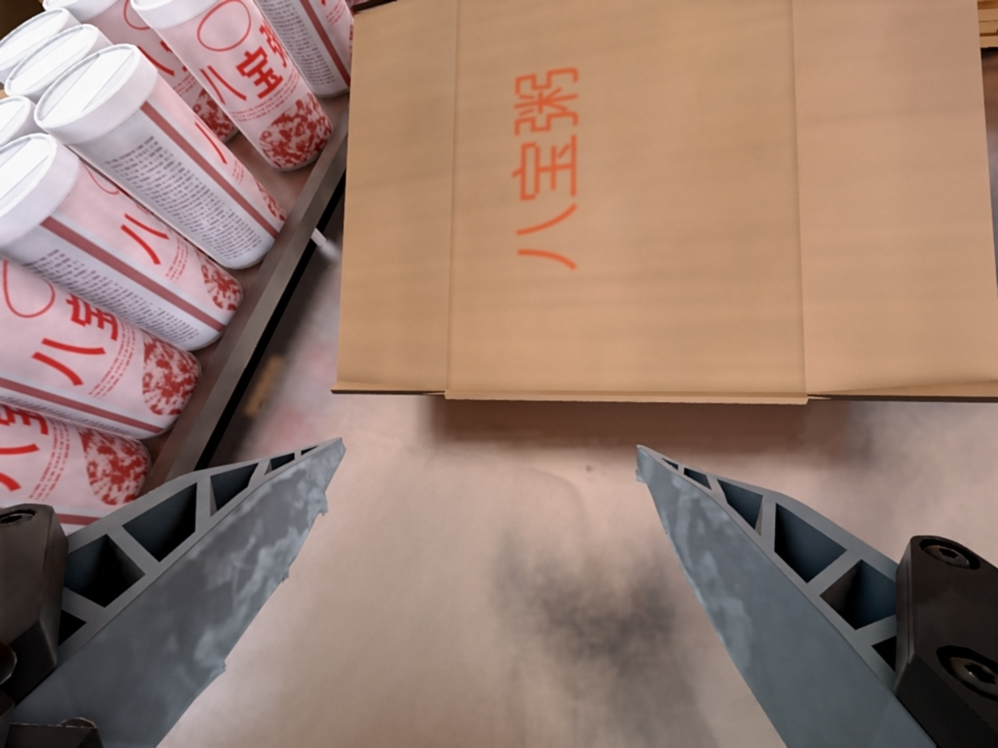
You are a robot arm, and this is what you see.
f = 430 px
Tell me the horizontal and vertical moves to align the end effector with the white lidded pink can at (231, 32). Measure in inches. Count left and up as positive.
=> [6.7, 7.6]
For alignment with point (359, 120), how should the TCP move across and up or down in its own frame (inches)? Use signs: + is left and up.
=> [2.8, 4.9]
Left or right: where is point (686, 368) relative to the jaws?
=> right
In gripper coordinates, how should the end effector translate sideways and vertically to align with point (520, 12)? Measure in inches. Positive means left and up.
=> [-0.5, 6.6]
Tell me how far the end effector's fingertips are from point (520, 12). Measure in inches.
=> 8.3
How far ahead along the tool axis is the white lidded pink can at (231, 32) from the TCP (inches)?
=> 8.4
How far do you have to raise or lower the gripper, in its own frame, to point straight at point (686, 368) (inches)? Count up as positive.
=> 0.6
